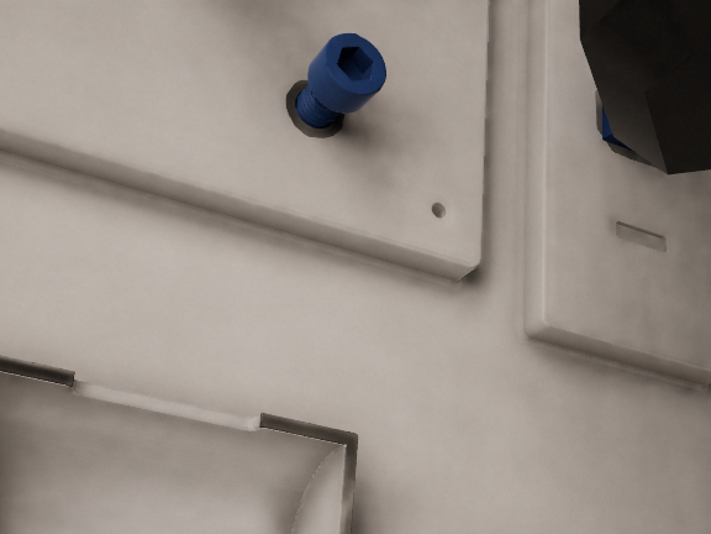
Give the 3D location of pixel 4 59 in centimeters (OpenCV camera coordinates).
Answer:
(-6.1, -3.6, 21.1)

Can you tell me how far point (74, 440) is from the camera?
0.20 m

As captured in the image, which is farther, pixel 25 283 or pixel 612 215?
pixel 612 215

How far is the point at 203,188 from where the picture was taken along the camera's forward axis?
22.0cm

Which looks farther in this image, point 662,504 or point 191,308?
point 662,504

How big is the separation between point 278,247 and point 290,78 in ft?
0.11

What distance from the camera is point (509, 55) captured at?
0.918 ft

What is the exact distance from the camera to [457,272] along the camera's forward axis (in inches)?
9.58

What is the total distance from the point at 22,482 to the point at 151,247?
0.160ft

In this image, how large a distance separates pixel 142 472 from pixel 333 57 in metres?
0.08

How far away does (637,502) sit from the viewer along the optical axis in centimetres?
25.0

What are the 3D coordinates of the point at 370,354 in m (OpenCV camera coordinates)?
(0.003, 0.017, 0.233)

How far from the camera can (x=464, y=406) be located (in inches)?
9.40

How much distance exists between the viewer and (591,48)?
0.11 meters

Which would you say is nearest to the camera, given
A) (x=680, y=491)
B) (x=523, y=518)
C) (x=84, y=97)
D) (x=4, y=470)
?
(x=4, y=470)

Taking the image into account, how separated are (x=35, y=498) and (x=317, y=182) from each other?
0.08 meters

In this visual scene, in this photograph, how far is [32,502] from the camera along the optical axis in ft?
0.64
